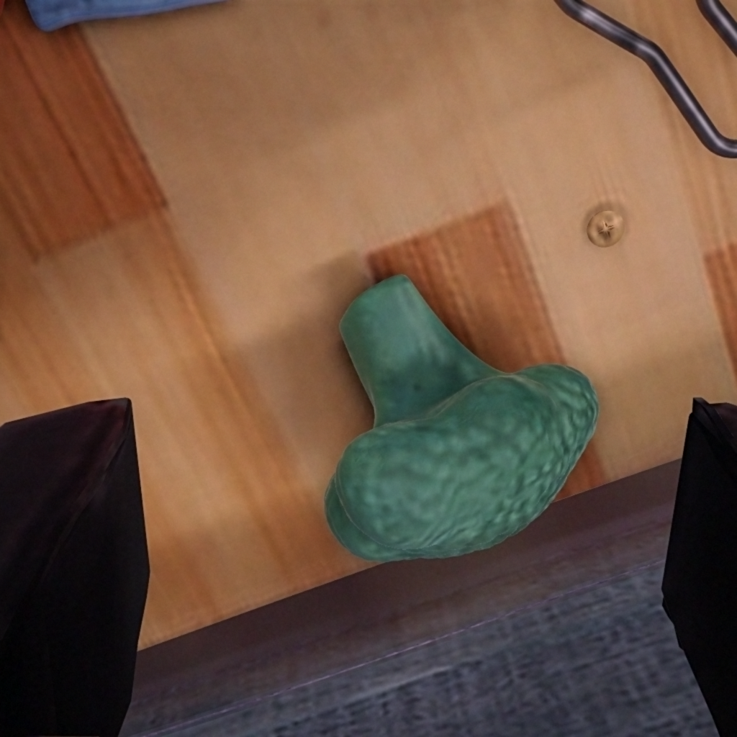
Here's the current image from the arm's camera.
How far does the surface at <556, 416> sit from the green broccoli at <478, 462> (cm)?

around 1.6 cm

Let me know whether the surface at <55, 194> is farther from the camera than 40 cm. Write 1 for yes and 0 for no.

0

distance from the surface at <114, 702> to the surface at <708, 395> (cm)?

around 14.5 cm

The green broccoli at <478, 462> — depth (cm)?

around 13.9 cm

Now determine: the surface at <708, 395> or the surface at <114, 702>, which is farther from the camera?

the surface at <708, 395>

